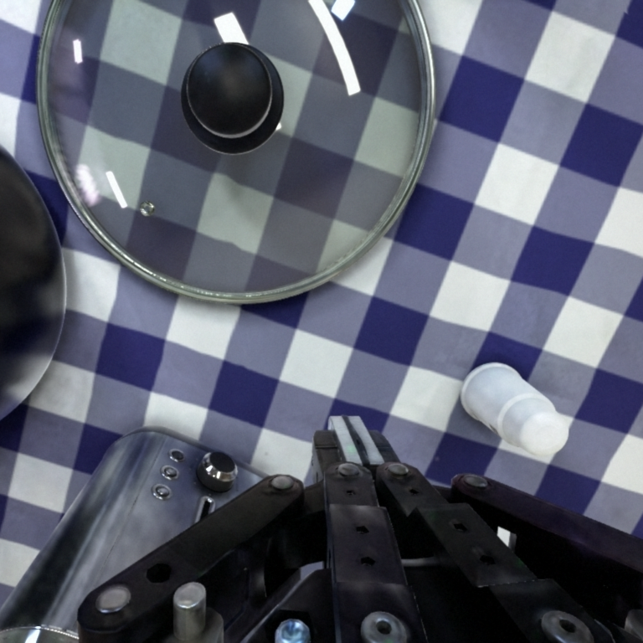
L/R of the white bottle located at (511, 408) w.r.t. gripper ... right
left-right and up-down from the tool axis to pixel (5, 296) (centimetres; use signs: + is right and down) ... [-15.5, -4.2]
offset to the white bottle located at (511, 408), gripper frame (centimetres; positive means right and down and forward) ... [12.6, 3.3, 11.0]
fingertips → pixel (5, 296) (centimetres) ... 17.6
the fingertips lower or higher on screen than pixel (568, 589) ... higher
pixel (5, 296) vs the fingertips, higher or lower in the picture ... higher
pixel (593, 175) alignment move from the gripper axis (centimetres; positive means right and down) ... [19.1, -11.0]
